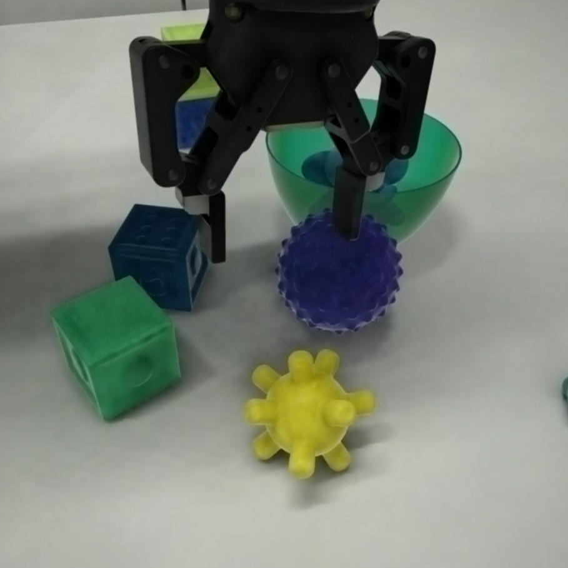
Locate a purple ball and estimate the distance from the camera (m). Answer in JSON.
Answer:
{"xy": [324, 297], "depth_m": 0.367}

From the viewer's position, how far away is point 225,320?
42.4cm

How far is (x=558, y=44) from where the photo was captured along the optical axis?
2.791 ft

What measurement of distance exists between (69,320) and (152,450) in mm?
91

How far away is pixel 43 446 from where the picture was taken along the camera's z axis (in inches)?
13.59

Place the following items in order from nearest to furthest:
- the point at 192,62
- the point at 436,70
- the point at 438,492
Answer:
1. the point at 192,62
2. the point at 438,492
3. the point at 436,70

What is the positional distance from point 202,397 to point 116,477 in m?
0.070

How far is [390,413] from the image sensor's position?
368 millimetres

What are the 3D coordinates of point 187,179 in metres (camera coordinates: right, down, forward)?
(-0.043, -0.047, 0.263)

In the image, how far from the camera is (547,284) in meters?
0.460

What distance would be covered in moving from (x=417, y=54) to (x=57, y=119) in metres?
0.493

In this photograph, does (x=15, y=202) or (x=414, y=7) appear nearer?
(x=15, y=202)

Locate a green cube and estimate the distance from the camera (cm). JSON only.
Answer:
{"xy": [119, 352], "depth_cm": 33.1}

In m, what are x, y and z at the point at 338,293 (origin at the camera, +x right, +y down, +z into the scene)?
(0.034, 0.006, 0.363)

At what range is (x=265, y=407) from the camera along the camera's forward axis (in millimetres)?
308

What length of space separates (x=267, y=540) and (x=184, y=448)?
2.90 inches

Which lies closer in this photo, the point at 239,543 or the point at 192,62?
the point at 192,62

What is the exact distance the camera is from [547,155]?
1.998 feet

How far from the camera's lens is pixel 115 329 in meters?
0.344

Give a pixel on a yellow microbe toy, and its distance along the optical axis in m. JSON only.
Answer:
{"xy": [321, 417], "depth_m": 0.307}
